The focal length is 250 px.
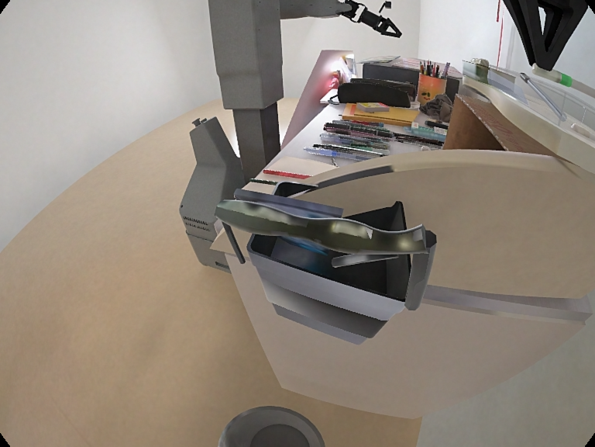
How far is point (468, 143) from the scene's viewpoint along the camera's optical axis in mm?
360

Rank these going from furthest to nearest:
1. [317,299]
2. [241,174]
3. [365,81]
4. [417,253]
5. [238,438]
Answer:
[241,174]
[365,81]
[238,438]
[317,299]
[417,253]

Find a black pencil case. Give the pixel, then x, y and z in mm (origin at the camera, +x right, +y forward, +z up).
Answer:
(364, 90), at (191, 629, 379)

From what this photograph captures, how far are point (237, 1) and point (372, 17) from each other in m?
0.495

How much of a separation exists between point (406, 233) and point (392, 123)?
0.559m

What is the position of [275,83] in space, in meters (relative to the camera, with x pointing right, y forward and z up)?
(-0.072, 0.731, 0.458)

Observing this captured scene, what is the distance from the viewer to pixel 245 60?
607 millimetres

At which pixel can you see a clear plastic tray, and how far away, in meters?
[539, 97], 0.110 meters

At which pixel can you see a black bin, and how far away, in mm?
(365,277), 154 mm

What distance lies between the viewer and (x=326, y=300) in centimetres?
13.5

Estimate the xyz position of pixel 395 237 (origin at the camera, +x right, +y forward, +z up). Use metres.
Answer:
(0.032, 0.079, -0.004)

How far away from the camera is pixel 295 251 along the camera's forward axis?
0.575ft

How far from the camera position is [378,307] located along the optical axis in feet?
0.375

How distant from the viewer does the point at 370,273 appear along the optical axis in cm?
15.6

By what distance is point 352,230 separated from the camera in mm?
82

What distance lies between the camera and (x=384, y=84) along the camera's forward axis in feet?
2.157

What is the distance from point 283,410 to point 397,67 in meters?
1.226

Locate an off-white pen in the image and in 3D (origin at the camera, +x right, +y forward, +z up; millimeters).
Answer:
[534, 67], at (188, 105, 123)

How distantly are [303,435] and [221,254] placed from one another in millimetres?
743

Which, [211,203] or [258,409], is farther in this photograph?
[211,203]

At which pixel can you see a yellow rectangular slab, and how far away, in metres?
(350, 112), 0.582 metres

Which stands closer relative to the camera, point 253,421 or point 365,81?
point 253,421
